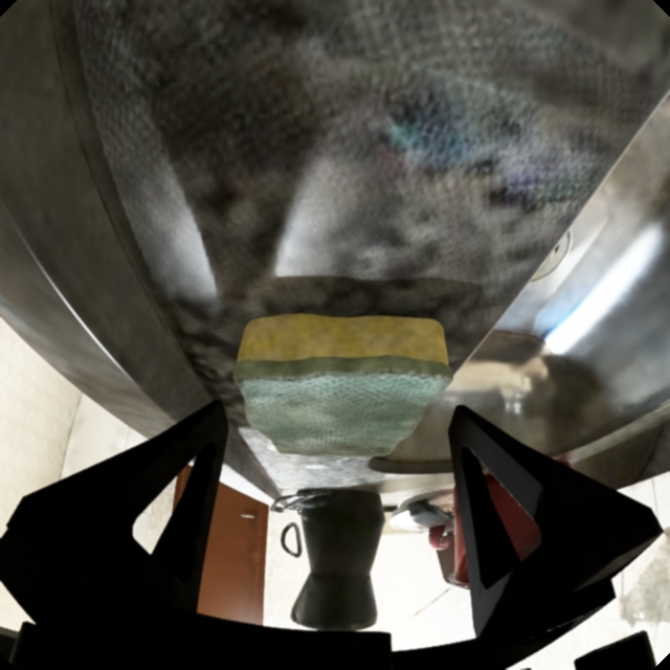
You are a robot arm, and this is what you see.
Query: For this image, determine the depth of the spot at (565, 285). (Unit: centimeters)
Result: The camera is 29.1cm from the spot at (565, 285).
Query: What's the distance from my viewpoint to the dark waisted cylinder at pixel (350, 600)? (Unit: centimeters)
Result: Roughly 40.8cm from the viewpoint.
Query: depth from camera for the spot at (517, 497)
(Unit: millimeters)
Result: I'd say 60mm.
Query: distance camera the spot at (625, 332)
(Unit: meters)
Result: The camera is 0.254m from the spot at (625, 332).
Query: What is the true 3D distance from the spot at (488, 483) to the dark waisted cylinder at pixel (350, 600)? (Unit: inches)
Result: Estimated: 12.2in.
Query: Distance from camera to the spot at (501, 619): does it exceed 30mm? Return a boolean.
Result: True
